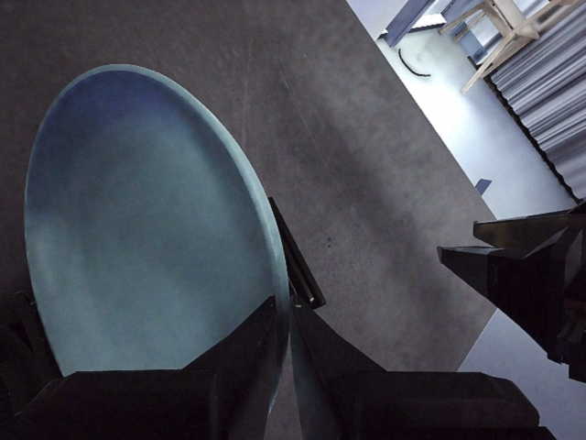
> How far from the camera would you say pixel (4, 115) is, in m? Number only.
0.314
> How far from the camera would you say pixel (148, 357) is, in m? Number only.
0.198
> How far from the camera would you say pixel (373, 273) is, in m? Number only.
0.447
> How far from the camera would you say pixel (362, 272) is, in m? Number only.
0.440
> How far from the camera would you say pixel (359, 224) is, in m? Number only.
0.469
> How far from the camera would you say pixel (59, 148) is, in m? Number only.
0.195
